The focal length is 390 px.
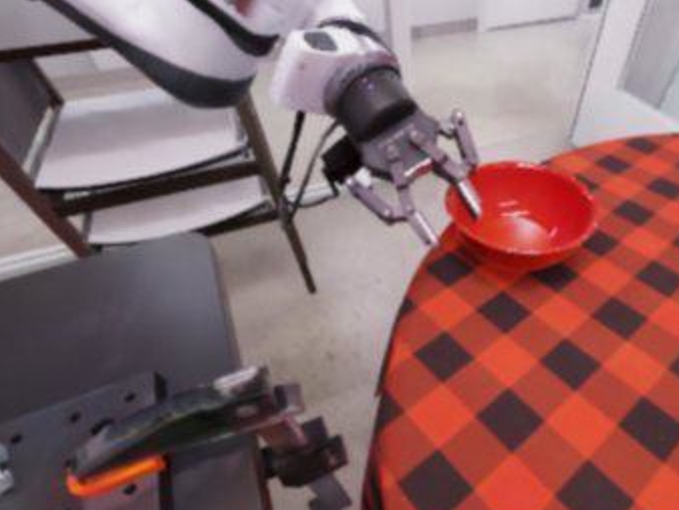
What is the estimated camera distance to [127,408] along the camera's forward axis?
229mm

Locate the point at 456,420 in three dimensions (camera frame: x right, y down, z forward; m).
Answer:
(0.100, 0.136, 0.285)

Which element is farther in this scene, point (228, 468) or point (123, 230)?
point (123, 230)

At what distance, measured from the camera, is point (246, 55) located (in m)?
0.407

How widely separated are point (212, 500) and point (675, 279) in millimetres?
448

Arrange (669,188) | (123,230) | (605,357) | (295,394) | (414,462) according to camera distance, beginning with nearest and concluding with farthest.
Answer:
(295,394) → (414,462) → (605,357) → (669,188) → (123,230)

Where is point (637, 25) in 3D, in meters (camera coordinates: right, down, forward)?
(1.184, -0.882, 1.387)

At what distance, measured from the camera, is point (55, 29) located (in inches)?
38.65

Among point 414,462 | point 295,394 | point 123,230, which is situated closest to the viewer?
point 295,394

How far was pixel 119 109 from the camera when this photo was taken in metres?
1.327

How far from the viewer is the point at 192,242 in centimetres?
34.6

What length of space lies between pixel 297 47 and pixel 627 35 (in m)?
1.751

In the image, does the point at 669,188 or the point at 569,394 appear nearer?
the point at 569,394

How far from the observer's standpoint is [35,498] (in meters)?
0.203

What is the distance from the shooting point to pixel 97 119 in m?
1.293

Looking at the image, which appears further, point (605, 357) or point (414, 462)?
point (605, 357)

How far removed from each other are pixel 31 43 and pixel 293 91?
0.749 m

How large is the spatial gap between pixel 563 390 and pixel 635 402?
59 mm

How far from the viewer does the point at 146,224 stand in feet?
3.909

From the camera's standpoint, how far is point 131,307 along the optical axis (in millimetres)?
304

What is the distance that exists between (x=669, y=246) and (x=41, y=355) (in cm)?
56.2

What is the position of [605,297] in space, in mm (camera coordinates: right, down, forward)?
(276, 44, 336)

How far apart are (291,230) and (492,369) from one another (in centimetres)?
99.3
